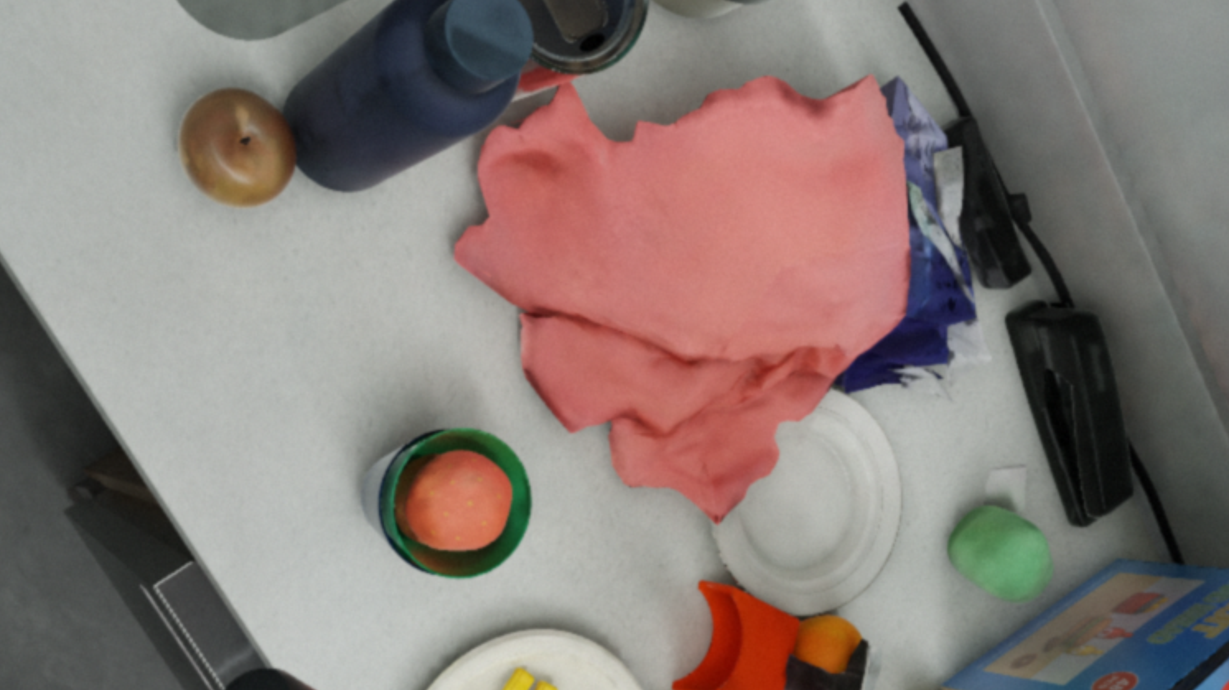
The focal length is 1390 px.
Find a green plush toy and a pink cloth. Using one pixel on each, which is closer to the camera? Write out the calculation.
Green plush toy: pixel (984, 532), depth: about 97.8 cm
Pink cloth: pixel (653, 292), depth: about 81.0 cm
Compare the depths: 81.0 < 97.8
Closer: pink cloth
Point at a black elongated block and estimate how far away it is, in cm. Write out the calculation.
Pixel: (1070, 428)
Edges: (1047, 303), (1108, 513)
Size in pixels = sqrt((1108 - 1047)^2 + (513 - 303)^2) = 219 px
True size: about 16.1 cm
Distance from the camera = focal length * true size / size in pixels = 1390 * 16.1 / 219 = 102.2 cm
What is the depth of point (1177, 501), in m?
1.068
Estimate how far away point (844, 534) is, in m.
0.962
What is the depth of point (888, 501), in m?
0.962
